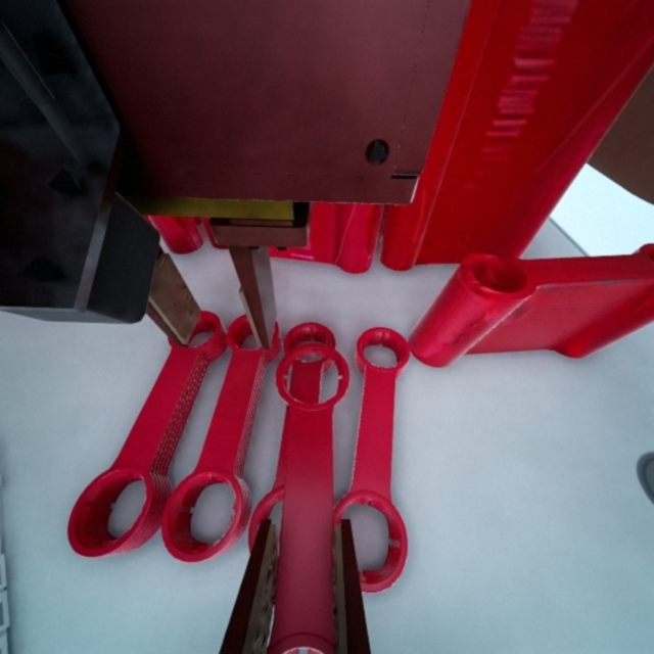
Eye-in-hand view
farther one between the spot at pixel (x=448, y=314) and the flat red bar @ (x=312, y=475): the spot at pixel (x=448, y=314)
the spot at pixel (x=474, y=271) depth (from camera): 17.2 cm
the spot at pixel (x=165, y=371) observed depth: 17.8 cm
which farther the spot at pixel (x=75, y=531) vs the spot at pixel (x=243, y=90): the spot at pixel (x=75, y=531)
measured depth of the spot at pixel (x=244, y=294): 9.8 cm
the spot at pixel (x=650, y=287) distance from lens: 15.6 cm
